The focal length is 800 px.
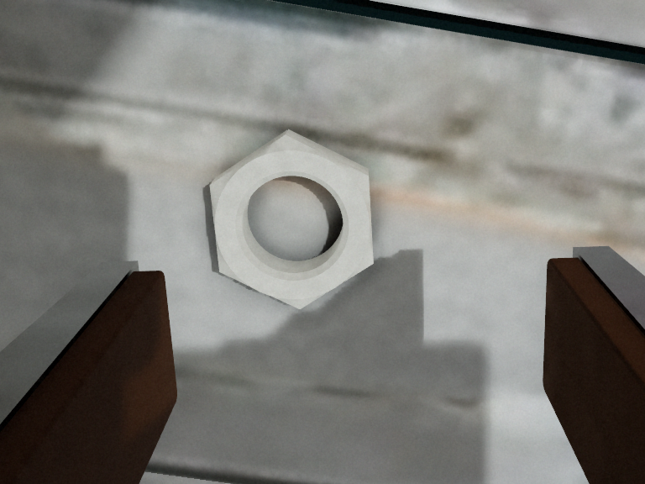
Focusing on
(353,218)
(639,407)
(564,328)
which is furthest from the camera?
(353,218)

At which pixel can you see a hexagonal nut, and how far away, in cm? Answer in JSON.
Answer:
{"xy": [229, 200], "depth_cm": 12.1}

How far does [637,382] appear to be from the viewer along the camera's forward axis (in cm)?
5.5

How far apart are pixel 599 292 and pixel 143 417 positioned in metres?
0.043

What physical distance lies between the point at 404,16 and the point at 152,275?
0.065m

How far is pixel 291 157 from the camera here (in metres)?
0.119

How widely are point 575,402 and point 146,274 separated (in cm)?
4.4

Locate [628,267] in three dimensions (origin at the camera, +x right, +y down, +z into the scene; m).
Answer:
(0.030, 0.002, 0.076)

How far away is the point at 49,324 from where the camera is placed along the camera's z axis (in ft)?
0.227

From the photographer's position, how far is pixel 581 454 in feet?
0.232

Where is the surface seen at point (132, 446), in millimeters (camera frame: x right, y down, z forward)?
(-17, 18, 71)

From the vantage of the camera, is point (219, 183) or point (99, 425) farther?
point (219, 183)

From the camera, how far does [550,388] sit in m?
0.082

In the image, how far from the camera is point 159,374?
81 millimetres

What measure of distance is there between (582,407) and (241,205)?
6.6 cm

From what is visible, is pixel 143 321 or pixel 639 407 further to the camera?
pixel 143 321

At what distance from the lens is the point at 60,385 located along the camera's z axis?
2.33 inches

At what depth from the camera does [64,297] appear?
0.076m
